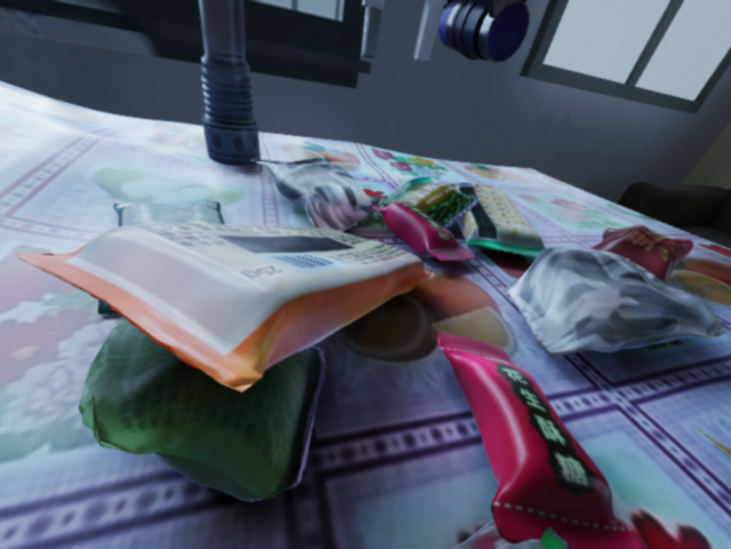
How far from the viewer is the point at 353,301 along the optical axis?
8.8 centimetres

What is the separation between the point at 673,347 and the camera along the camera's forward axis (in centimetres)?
15.5

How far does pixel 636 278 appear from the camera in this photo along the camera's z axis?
0.499 ft

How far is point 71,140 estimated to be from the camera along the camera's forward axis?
0.19m

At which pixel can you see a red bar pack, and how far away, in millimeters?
(561, 475), 71 millimeters

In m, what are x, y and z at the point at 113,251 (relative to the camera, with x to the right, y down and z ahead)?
(-0.059, -0.005, 0.067)

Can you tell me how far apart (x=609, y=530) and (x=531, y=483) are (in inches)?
0.87

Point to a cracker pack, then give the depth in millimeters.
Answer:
(492,224), 207 millimeters

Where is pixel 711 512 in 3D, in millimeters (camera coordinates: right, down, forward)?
(100, 69, 90)

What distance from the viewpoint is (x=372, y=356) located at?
0.11 metres

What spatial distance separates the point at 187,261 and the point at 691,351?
0.736 feet

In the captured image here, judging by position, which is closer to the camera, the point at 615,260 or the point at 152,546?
the point at 152,546

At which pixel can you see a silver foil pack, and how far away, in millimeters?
[619,301], 136 millimeters

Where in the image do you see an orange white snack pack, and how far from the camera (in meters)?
[197,304], 0.056 meters

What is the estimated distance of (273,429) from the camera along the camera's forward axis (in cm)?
6.8

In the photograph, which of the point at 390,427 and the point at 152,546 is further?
the point at 390,427

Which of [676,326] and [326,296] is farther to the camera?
[676,326]

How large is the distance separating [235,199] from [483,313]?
0.585 ft

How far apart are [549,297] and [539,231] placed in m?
0.14

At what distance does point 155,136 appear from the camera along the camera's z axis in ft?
0.88

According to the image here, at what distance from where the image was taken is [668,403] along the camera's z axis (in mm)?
124
